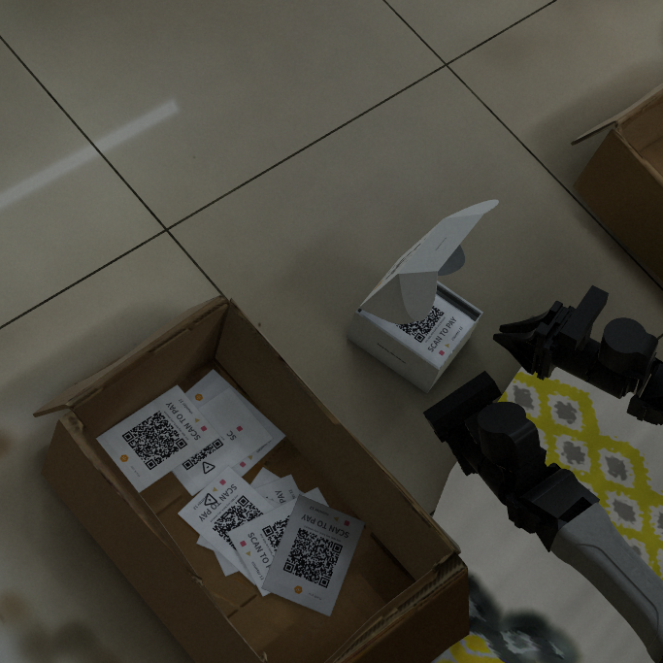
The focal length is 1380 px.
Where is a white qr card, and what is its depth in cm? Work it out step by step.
Position in the image: (316, 531)
Opposite edges: (295, 602), (333, 508)
Apparent size = sqrt((333 - 295)^2 + (602 - 508)^2) = 101 px
Physical size ≈ 14.8 cm
Depth = focal length * physical size / apparent size = 1380 * 14.8 / 101 = 202.2 cm
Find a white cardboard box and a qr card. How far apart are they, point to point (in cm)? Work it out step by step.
White cardboard box: at (414, 292), depth ≈ 189.1 cm
Qr card: at (143, 454), depth ≈ 195.7 cm
Difference in the image plane ≈ 44.3 cm
Depth difference = 195.7 - 189.1 = 6.6 cm
Total distance = sqrt(difference in the image plane^2 + depth difference^2) = sqrt(44.3^2 + 6.6^2) = 44.8 cm
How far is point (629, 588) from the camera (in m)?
1.519
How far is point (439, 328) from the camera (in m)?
2.074
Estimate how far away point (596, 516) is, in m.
1.563
